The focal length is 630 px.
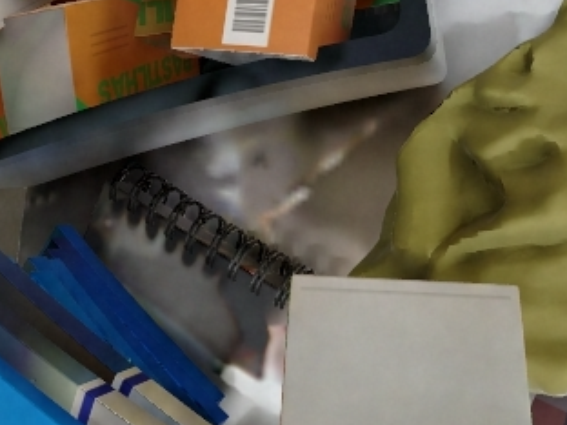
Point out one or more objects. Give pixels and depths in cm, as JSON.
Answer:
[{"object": "black crate", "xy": [79, 138], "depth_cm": 22.5}, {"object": "yellow green cloth", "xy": [555, 197], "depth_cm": 18.5}]

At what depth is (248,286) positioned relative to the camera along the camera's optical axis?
29.9 cm

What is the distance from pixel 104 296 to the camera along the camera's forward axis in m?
0.301

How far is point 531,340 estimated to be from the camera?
0.578ft

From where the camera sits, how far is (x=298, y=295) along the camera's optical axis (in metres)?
0.111

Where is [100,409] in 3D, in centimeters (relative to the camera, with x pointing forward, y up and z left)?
(19.3, -6.1, 6.2)

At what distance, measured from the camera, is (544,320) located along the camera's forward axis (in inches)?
7.00

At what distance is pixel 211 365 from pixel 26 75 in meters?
0.162

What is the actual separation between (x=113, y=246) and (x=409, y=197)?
177 millimetres

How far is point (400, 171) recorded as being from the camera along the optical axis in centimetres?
22.3

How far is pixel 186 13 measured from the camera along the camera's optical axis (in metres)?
0.186

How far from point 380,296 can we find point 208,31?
11.0 cm

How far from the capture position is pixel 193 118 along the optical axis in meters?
0.254

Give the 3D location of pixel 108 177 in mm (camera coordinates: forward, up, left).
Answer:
(360, 22, 103)
